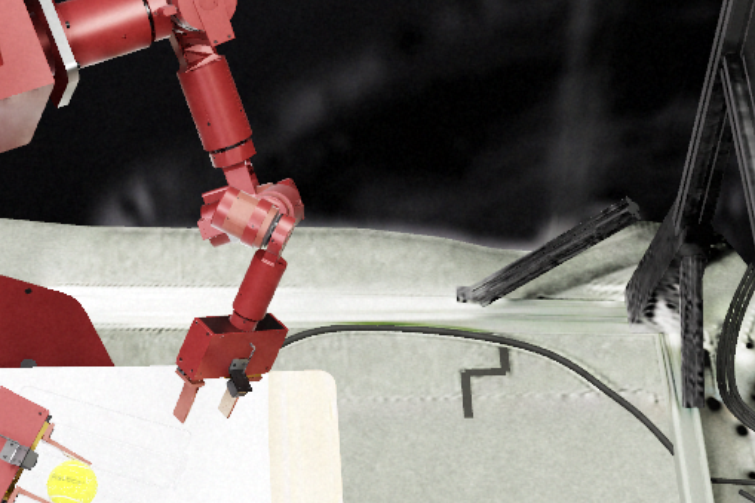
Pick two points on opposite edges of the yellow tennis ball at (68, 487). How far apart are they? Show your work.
Real size ≈ 6.3 cm
Endpoints: (54, 502), (90, 467)
Apparent size = sqrt((90 - 54)^2 + (502 - 467)^2) = 50 px
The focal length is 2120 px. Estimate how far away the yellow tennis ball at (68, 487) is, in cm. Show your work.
Distance = focal length * real size / apparent size = 2120 * 6.3 / 50 = 267.1 cm
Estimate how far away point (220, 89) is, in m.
3.02
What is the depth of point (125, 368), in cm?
310.0
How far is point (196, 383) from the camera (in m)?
2.83
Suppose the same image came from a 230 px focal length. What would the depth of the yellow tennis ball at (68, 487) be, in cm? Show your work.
Distance = focal length * real size / apparent size = 230 * 6.3 / 50 = 29.0 cm
